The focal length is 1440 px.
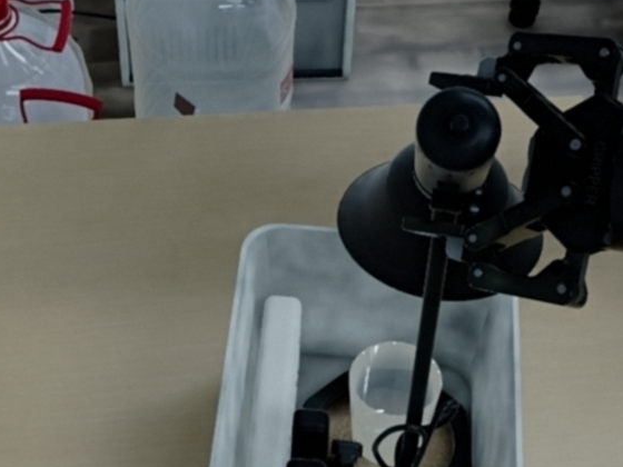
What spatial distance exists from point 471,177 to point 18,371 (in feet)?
1.995

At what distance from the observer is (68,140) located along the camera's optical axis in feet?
4.711

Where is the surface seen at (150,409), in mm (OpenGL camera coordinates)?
(-136, -149, -1228)

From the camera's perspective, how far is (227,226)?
1368 mm

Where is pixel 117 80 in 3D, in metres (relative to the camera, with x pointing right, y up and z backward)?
(-0.353, 0.278, -2.613)

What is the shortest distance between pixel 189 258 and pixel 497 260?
1.975 feet

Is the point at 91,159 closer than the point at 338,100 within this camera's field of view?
Yes

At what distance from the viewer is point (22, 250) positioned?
1339 millimetres

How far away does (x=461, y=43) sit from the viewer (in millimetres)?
2714

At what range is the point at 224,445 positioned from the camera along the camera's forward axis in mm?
1055

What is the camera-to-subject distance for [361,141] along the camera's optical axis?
1.450 meters

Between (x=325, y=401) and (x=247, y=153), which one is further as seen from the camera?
(x=247, y=153)

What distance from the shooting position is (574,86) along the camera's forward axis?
8.684 ft

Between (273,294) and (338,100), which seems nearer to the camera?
(273,294)

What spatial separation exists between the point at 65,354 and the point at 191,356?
11.1 centimetres

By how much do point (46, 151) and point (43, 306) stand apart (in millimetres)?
195

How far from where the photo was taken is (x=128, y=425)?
121.7 cm
